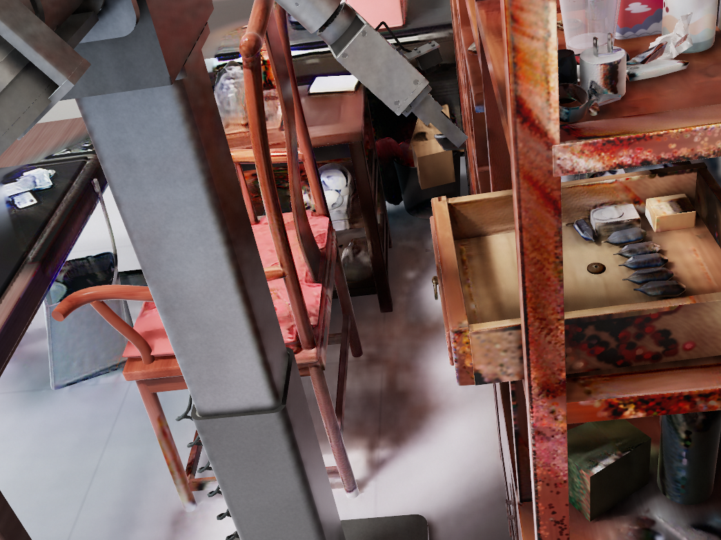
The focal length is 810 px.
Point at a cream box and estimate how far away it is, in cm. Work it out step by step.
Pixel: (673, 216)
Edge pixels: (645, 216), (695, 209)
Span in the image = √((695 - 645)² + (216 - 209)²) = 50 px
Real span ≈ 5.5 cm
Depth = focal length × real span / span in the image = 810 × 5.5 / 50 = 89.1 cm
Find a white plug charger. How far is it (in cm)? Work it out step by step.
Pixel: (599, 63)
Edge pixels: (579, 64), (626, 64)
Span in the image = 626 - 579 = 47 px
Real span ≈ 3.5 cm
Depth = focal length × real span / span in the image = 810 × 3.5 / 47 = 60.3 cm
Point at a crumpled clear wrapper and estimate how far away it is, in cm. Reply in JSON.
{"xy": [653, 56], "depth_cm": 64.4}
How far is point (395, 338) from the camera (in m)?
2.538
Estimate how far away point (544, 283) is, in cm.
66.7
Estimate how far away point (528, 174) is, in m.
0.608
